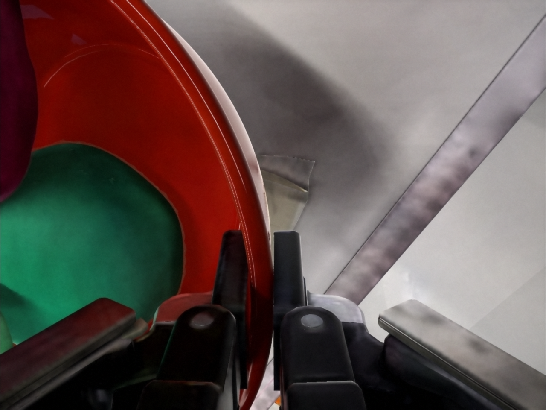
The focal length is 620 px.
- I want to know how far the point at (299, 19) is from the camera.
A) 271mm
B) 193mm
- B)
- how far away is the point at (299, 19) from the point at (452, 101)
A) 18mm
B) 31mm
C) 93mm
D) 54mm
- D)
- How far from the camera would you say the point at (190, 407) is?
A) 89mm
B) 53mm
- A)
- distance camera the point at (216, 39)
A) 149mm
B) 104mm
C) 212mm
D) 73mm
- C)
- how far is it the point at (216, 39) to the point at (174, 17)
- 18mm
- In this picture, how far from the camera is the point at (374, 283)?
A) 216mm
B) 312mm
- A)
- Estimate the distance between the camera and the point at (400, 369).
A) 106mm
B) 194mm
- A)
